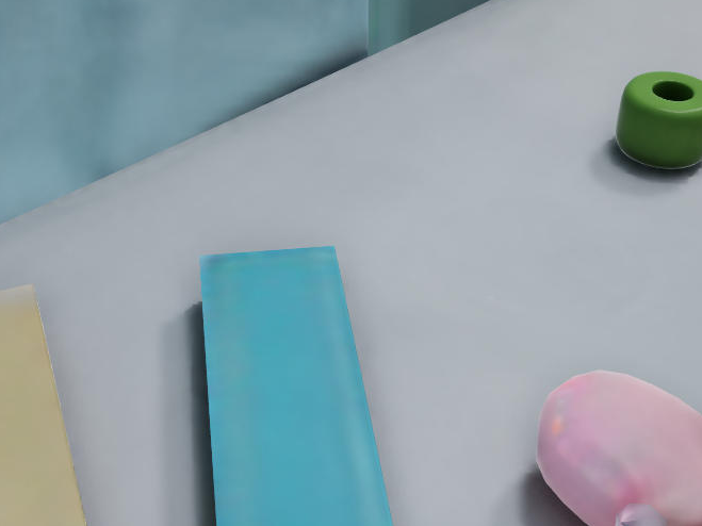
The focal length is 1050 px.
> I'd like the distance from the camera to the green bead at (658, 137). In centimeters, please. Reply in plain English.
The green bead at (658, 137) appears at a camera distance of 29.5 centimeters.
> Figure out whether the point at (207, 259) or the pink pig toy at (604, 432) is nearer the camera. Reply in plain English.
Between the point at (207, 259) and the pink pig toy at (604, 432), the nearer to the camera turns out to be the pink pig toy at (604, 432).
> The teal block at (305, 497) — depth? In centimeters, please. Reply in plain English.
The estimated depth of the teal block at (305, 497) from the camera is 19.3 centimeters.
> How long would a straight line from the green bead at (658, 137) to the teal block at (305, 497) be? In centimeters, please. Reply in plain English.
From the green bead at (658, 137) to the teal block at (305, 497) it is 16.1 centimeters.
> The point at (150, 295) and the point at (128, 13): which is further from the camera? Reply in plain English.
Between the point at (128, 13) and the point at (150, 295), the one that lies farther from the camera is the point at (128, 13).
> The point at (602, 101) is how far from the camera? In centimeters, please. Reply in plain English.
The camera sees the point at (602, 101) at a depth of 33.5 centimeters.
